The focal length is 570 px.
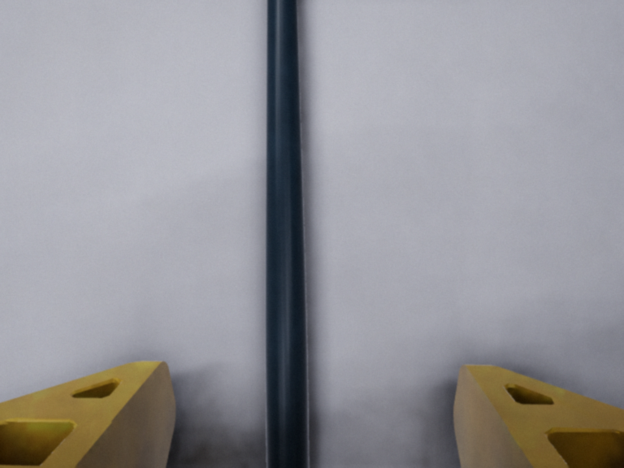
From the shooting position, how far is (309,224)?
99 millimetres

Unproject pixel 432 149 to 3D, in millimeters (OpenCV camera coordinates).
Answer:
(21, -15, 97)

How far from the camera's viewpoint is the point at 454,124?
9.6cm

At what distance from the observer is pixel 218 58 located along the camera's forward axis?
97 millimetres

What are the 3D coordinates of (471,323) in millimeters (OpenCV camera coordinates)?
(28, 16, 100)

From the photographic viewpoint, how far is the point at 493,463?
0.250 ft

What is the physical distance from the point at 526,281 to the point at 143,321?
0.069m

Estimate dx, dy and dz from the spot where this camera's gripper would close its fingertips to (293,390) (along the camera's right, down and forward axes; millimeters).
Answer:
(-3, 1, 0)

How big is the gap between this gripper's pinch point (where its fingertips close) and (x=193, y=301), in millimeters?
26

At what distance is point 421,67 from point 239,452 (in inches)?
3.00

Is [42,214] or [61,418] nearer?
[61,418]

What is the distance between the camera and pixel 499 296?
99 millimetres

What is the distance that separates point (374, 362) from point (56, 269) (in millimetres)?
60

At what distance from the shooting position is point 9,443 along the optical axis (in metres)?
0.074

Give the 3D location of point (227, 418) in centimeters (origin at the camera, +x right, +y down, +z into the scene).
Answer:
(-1.6, 3.4, 10.4)

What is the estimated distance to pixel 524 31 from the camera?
0.094 m

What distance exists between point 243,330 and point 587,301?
0.061 metres

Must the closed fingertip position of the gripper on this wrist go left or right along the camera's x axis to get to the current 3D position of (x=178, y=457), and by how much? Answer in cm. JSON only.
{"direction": "left", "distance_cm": 2.5}

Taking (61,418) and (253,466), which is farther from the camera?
(253,466)

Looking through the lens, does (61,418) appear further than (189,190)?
No

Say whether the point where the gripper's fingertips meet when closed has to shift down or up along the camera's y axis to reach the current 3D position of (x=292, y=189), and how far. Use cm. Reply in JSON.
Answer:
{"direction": "up", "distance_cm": 3.3}

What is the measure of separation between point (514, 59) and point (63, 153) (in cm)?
7.9

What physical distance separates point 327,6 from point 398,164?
29mm

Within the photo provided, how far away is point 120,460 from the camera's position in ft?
0.247

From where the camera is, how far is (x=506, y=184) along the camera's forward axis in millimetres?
97
